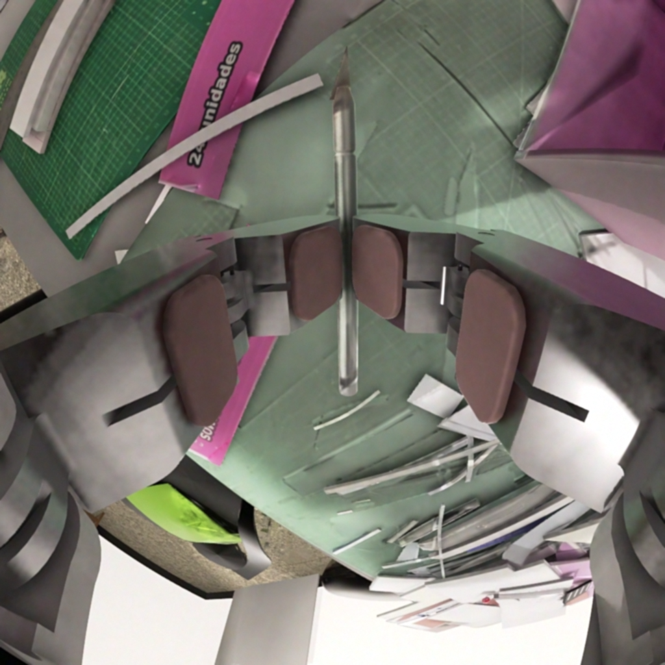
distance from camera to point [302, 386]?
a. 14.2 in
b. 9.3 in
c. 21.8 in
b
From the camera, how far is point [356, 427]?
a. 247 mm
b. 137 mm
a
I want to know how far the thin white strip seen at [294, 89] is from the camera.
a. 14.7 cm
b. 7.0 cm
a
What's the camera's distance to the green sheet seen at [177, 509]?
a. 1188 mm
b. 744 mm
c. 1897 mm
b
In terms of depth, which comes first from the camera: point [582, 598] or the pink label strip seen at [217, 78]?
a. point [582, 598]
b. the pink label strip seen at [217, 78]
b
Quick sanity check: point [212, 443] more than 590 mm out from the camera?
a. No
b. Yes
a
